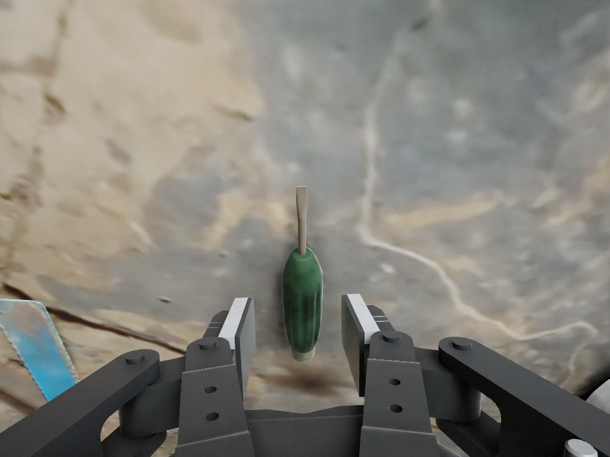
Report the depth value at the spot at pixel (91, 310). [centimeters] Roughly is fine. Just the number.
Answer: 17
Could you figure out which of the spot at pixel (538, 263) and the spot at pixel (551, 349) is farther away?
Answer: spot at pixel (551, 349)
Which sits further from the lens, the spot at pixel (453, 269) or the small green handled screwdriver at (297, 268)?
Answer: spot at pixel (453, 269)
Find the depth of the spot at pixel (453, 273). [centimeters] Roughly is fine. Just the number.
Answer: 16
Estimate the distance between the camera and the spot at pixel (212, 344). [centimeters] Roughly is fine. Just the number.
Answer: 11
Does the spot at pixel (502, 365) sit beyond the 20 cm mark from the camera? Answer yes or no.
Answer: No.
